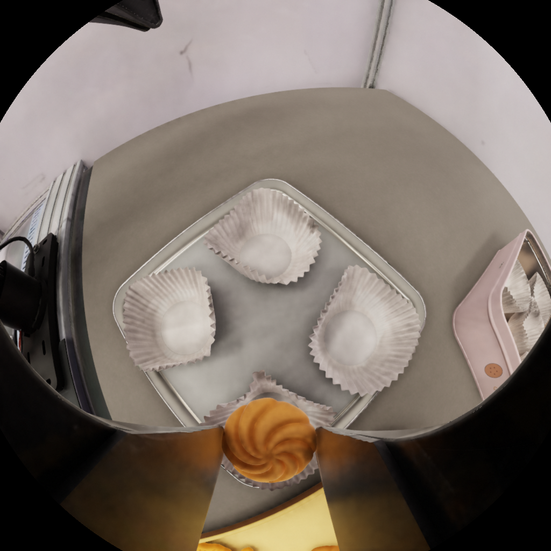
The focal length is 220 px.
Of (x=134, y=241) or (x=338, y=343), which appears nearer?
(x=338, y=343)

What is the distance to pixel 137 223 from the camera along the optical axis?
185 millimetres

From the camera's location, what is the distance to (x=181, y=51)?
20.4 centimetres

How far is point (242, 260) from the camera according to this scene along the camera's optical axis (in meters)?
0.165

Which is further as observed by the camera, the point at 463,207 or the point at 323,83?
the point at 323,83

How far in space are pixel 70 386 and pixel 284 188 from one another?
0.916 ft

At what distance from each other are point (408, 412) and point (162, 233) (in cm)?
25.5

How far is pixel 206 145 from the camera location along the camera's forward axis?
9.20 inches

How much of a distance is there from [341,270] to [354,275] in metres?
0.032

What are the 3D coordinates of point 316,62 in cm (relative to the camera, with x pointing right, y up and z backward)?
(9.5, 49.1, -32.0)

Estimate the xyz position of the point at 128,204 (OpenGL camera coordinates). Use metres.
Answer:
(-0.165, 0.080, -0.196)

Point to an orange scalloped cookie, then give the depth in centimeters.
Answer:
[284,437], 6.7 centimeters

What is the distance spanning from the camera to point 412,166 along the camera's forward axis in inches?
8.94

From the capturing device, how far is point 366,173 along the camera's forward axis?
0.699 ft

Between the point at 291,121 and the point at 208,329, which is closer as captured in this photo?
the point at 208,329

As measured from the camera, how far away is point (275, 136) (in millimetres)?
240

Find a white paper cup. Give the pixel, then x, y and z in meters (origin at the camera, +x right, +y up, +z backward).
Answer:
(167, 341), at (-0.078, -0.048, -0.139)

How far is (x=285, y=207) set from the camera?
0.498 ft

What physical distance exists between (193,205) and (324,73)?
496 mm
